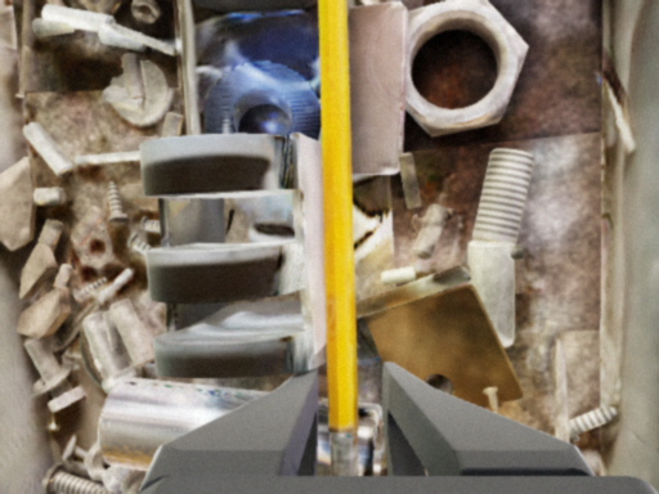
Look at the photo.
nearer the camera, the spot at pixel [427, 57] or the spot at pixel [261, 272] ... the spot at pixel [261, 272]
nearer the camera, the spot at pixel [372, 332] or the spot at pixel [45, 102] ... the spot at pixel [372, 332]
nearer the camera, the large hex nut at [451, 14] or the spot at pixel [408, 452] ... the spot at pixel [408, 452]
the spot at pixel [324, 152] camera distance ... 6.1 inches
Euclidean distance the large hex nut at [451, 14] to the spot at pixel [45, 102] ... 5.6 inches
